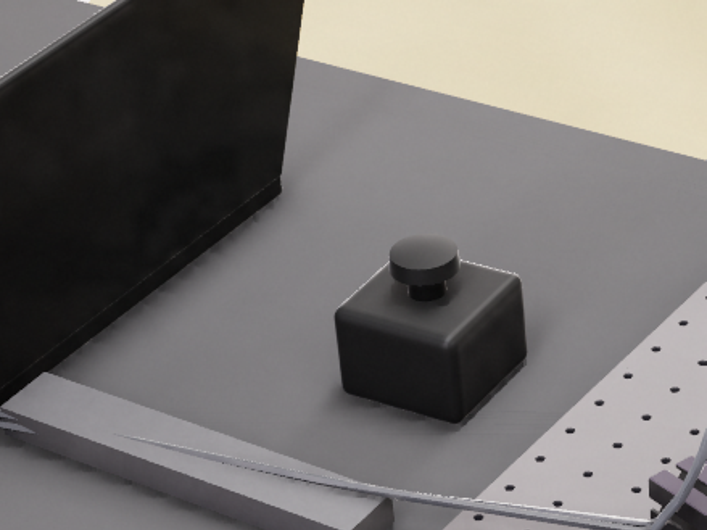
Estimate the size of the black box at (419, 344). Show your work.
Real size ≈ 10.1 cm
Endpoints: (370, 400), (489, 267)
Size in the image = √((489 − 370)² + (400 − 267)²) = 178 px
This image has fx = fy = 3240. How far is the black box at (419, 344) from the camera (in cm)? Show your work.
Distance = focal length × real size / size in the image = 3240 × 10.1 / 178 = 183.8 cm
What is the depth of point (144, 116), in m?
1.84
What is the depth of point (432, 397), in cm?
179.3
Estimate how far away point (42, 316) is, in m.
1.86
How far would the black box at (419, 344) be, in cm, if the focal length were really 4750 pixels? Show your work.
Distance = focal length × real size / size in the image = 4750 × 10.1 / 178 = 269.5 cm
